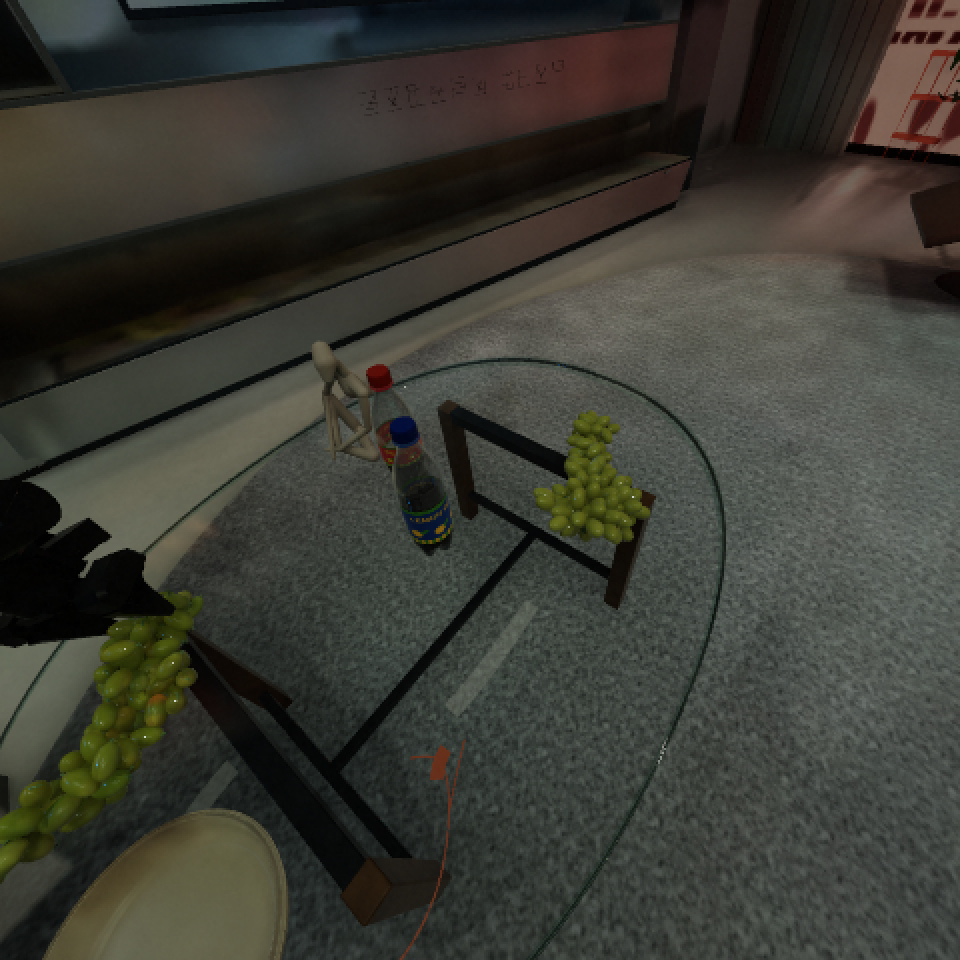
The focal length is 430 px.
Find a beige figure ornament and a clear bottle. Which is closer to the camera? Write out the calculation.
Beige figure ornament: at (329, 365), depth ≈ 62.8 cm
Clear bottle: at (427, 509), depth ≈ 53.2 cm
Compare the depths: 53.2 < 62.8
Answer: clear bottle
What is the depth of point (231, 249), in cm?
159.1
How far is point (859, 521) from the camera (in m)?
1.080
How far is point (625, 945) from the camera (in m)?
0.619
